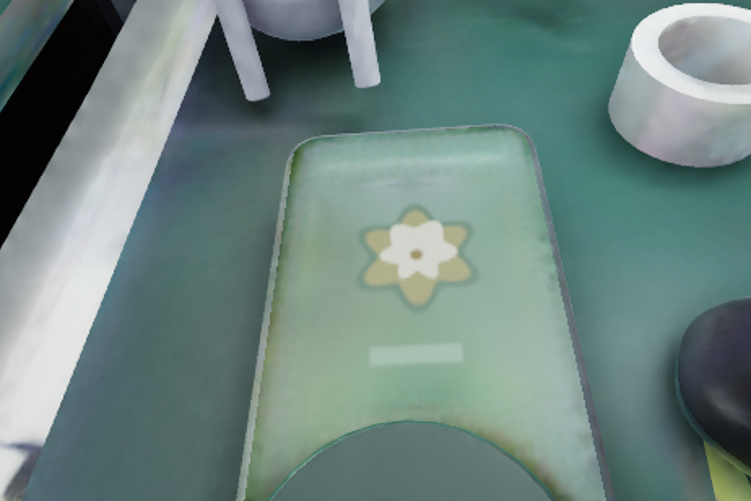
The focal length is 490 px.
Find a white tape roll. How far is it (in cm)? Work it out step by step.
Position in the image: (711, 77)
Edges: (681, 165), (737, 8)
Size in the image = √((737 - 681)² + (165 - 8)²) = 167 px
Real size ≈ 6.0 cm
Depth = focal length · real size / size in the image = 490 · 6.0 / 167 = 17.6 cm
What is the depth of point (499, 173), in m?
0.139
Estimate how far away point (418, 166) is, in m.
0.143
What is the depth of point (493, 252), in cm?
12.5
